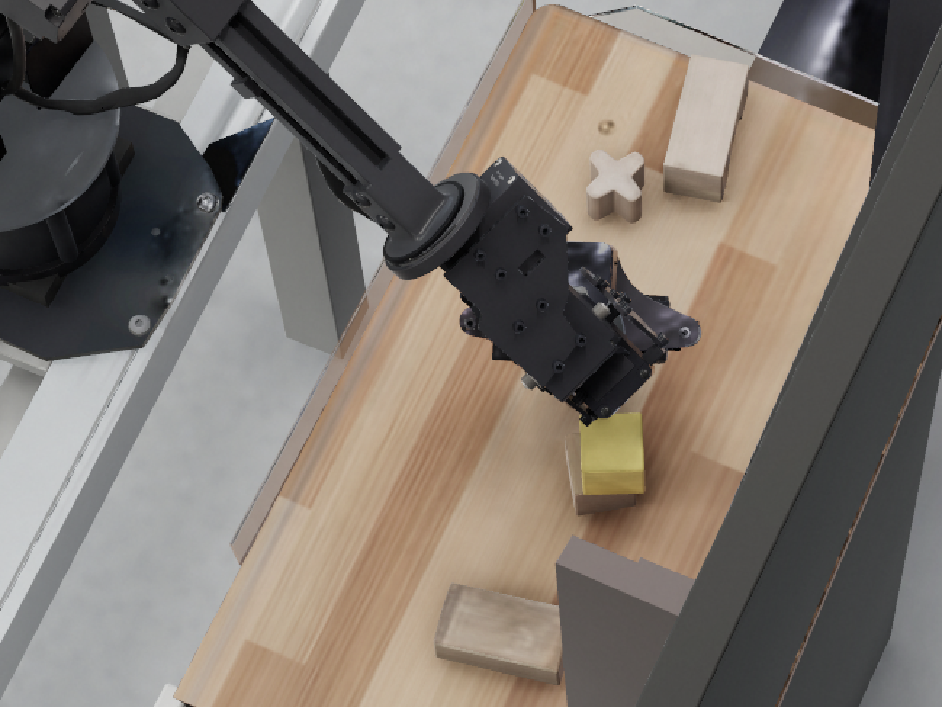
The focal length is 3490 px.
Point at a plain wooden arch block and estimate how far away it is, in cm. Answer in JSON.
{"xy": [726, 95], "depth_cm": 163.7}
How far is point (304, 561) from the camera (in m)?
1.575
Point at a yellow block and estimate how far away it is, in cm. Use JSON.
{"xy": [623, 444], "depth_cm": 153.8}
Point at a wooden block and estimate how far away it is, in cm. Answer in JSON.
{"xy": [498, 636], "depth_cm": 154.0}
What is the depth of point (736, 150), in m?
1.657
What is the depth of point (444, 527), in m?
1.582
